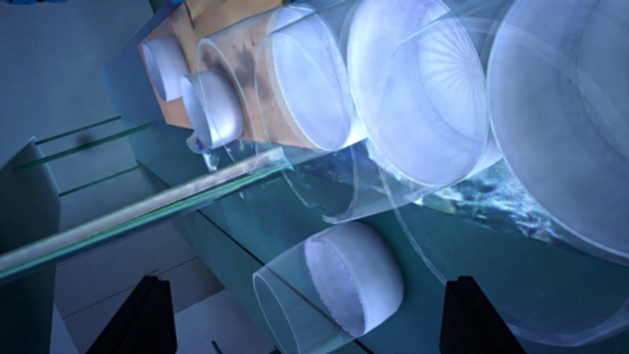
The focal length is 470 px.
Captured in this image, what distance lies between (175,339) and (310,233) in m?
0.813

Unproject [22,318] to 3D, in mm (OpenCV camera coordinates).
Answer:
(-775, 375, 1246)

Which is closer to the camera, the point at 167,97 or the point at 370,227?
the point at 370,227

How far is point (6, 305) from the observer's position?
3.816ft

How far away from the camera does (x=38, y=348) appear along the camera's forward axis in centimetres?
126.9

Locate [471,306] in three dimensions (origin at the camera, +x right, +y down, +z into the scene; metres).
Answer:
(0.038, 0.031, 0.112)

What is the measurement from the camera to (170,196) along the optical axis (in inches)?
31.24

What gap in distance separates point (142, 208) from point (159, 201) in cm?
2.8

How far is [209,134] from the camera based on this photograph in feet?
3.456

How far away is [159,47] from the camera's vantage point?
1.180 meters

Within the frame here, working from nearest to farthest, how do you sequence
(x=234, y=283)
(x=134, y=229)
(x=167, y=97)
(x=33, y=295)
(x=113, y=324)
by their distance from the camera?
1. (x=113, y=324)
2. (x=134, y=229)
3. (x=167, y=97)
4. (x=33, y=295)
5. (x=234, y=283)

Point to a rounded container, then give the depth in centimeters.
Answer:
[356, 296], 62.5 centimeters

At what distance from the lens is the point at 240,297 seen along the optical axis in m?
1.942

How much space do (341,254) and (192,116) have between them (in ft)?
1.874

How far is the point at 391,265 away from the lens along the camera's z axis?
656 millimetres

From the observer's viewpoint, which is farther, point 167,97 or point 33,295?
point 33,295

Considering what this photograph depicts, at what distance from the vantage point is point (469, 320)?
10.7 centimetres

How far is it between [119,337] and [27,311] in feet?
4.856
